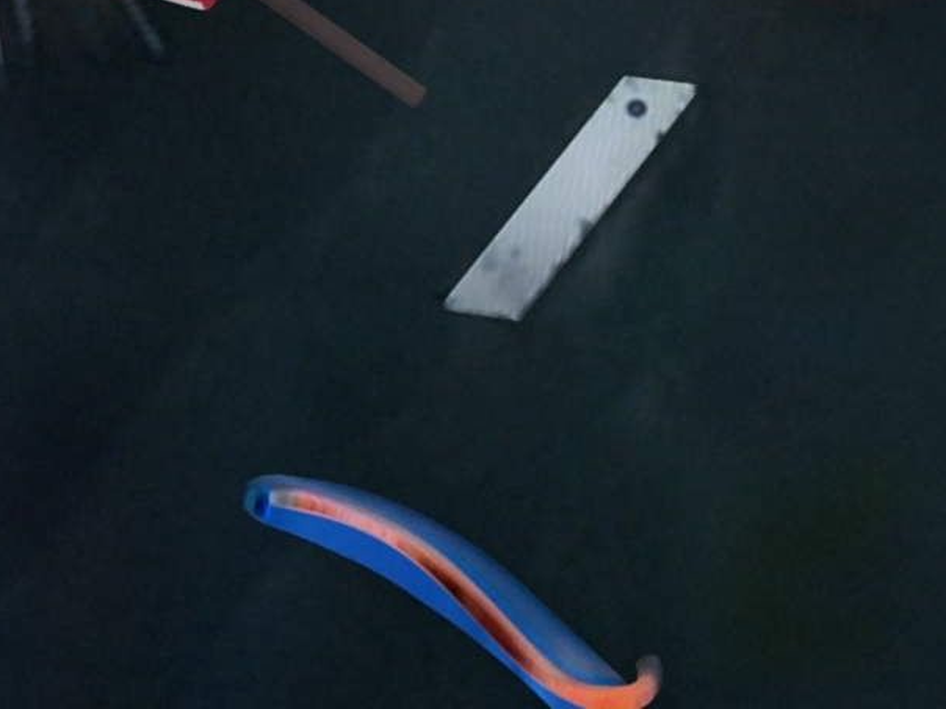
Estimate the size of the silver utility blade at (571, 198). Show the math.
Real size ≈ 7.9 cm
Edges: (479, 314), (665, 81)
Size in pixels = √((665 − 479)² + (314 − 81)²) = 298 px
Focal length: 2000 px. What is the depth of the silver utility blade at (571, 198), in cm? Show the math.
Depth = focal length × real size ÷ size in pixels = 2000 × 7.9 ÷ 298 = 53.0 cm
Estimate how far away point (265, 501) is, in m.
0.460
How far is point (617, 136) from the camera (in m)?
0.512
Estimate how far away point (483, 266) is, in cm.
49.6
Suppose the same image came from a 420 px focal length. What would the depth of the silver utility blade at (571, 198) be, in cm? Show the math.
Depth = focal length × real size ÷ size in pixels = 420 × 7.9 ÷ 298 = 11.1 cm
